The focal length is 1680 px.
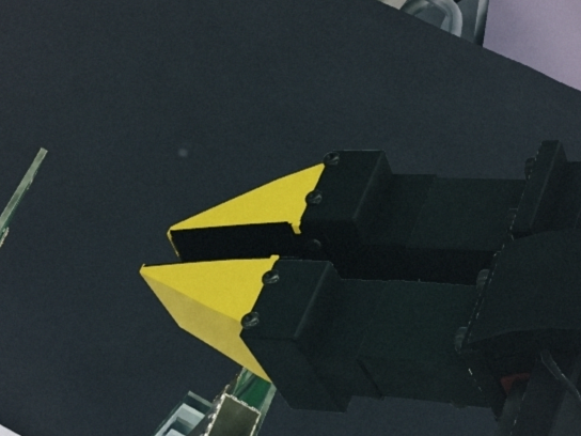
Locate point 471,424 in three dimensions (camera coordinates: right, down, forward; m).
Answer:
(0.068, 0.077, 0.631)

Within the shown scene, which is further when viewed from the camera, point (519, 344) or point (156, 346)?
point (156, 346)

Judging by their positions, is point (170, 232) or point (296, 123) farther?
point (296, 123)

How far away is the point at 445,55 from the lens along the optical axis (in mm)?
723

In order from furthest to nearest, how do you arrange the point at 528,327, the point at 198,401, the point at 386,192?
the point at 198,401 → the point at 386,192 → the point at 528,327

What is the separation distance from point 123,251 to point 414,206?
27.2 centimetres

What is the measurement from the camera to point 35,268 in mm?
587

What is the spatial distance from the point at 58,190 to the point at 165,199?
0.041m

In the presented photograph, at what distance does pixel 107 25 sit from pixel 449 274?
0.341 meters

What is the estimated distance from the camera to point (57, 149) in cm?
61.6

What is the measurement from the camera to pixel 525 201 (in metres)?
0.326

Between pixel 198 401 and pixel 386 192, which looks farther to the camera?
pixel 198 401

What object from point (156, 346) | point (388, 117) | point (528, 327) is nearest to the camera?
point (528, 327)

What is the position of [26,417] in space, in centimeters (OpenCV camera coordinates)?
(-8.7, 6.6, 55.7)

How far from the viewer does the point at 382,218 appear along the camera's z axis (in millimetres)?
349

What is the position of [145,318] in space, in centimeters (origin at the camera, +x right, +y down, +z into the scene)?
(-5.1, 3.6, 59.5)

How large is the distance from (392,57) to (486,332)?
0.420 m

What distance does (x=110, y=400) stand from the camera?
574 millimetres

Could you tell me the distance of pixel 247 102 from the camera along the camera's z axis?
0.665 m

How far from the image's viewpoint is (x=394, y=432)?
0.615m

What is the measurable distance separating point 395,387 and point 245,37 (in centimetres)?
37.2

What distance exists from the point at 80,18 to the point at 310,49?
0.323ft

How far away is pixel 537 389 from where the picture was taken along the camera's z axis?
29.5 cm
